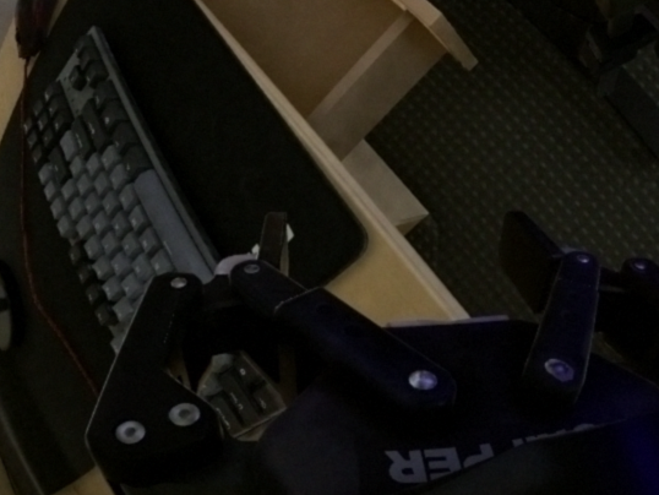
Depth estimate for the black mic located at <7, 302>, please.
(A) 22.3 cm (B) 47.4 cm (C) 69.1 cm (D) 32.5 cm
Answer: B
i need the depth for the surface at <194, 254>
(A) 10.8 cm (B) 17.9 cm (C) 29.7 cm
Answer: C
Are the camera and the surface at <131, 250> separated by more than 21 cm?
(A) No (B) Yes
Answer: B
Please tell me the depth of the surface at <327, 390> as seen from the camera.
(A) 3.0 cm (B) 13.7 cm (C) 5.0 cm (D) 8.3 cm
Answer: D
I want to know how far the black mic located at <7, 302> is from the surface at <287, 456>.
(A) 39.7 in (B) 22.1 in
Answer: B
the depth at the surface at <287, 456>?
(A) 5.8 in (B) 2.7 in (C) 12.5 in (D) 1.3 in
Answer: B
